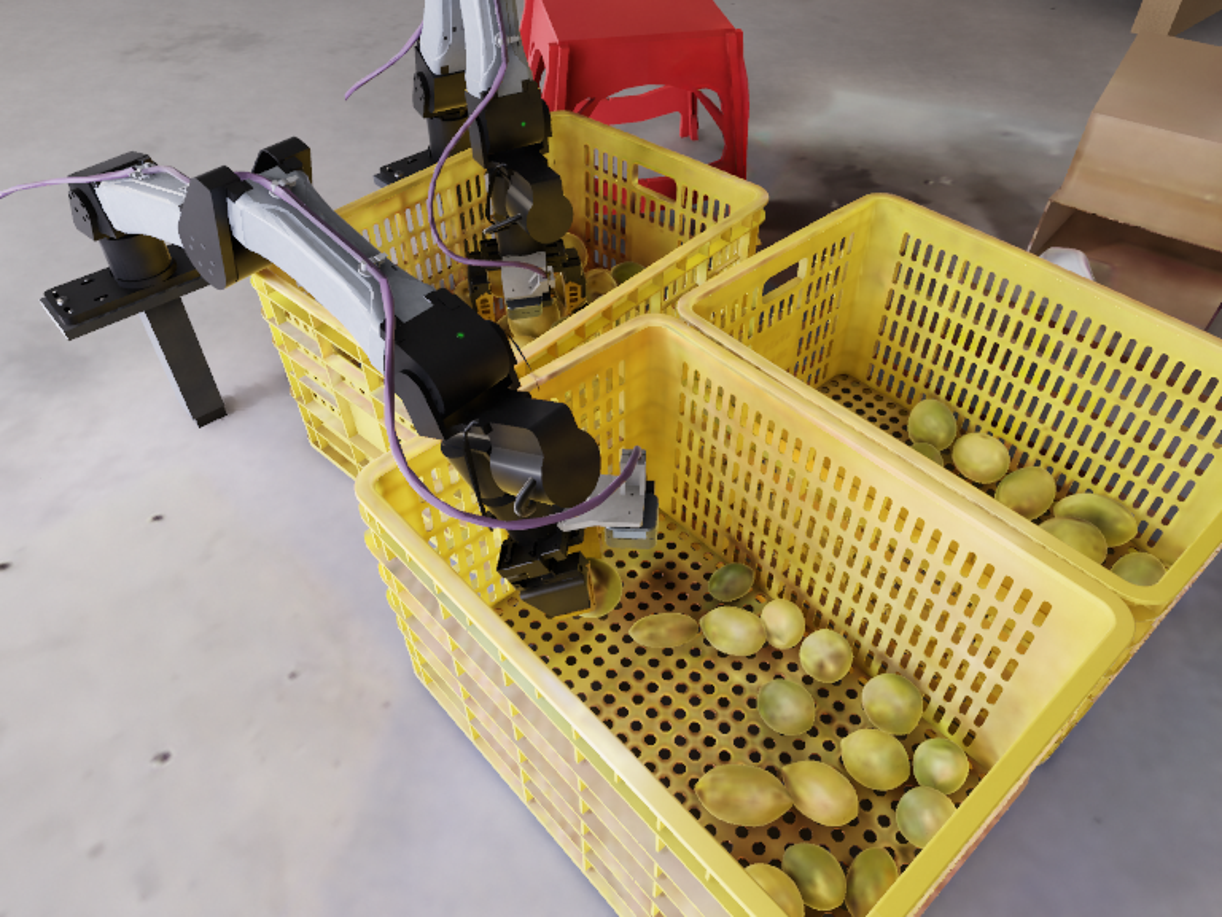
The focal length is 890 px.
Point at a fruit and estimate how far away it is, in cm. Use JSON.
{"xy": [791, 702], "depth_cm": 79.8}
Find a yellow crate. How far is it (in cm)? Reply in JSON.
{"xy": [852, 306], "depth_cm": 111.3}
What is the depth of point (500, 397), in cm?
66.6
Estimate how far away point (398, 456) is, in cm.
58.8
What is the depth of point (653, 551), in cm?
97.6
